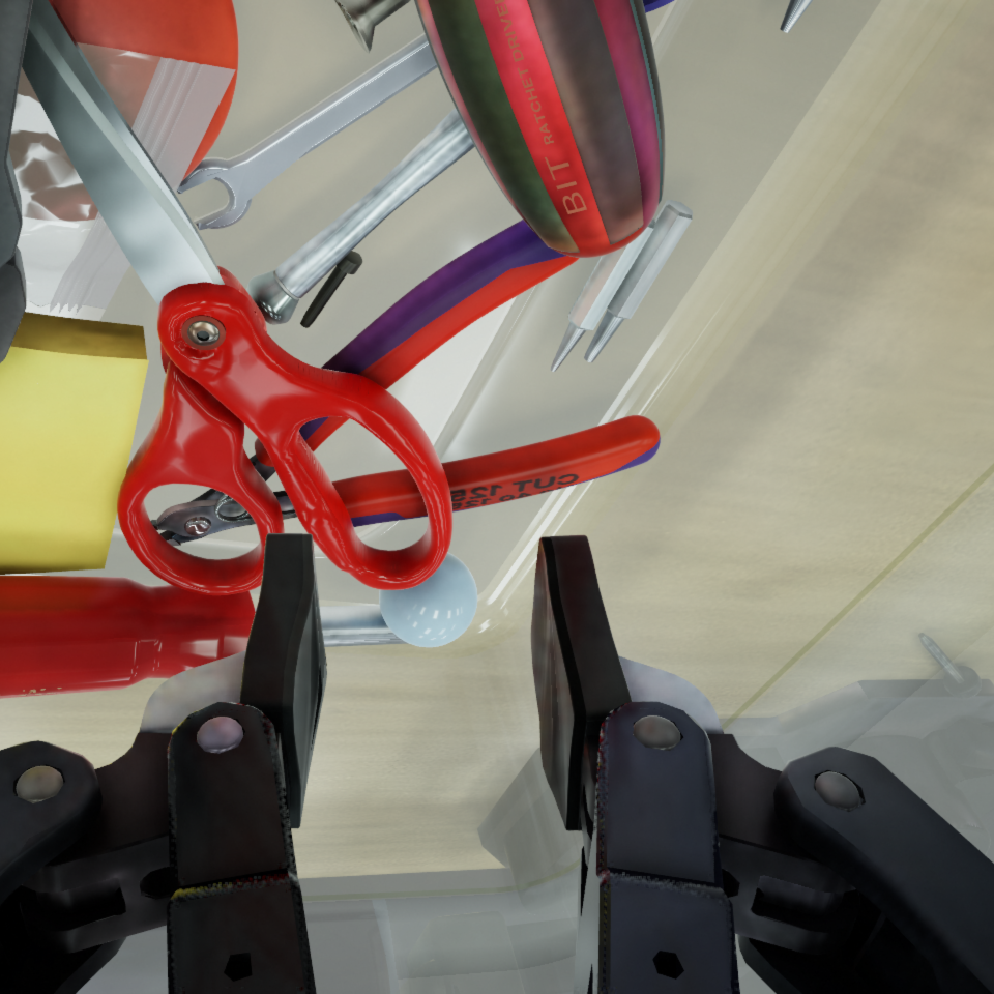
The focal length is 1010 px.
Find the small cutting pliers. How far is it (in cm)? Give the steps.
Pixel: (518, 254)
Endpoints: (426, 278), (461, 330)
Apparent size = √((461 − 426)² + (330 − 278)²) = 63 px
Physical size ≈ 1.3 cm
Distance = focal length × physical size / apparent size = 1010 × 1.3 / 63 = 20.8 cm
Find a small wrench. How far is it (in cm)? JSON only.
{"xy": [353, 107], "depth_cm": 18.1}
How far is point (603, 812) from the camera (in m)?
0.104
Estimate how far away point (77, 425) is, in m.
0.207
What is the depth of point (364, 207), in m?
0.191
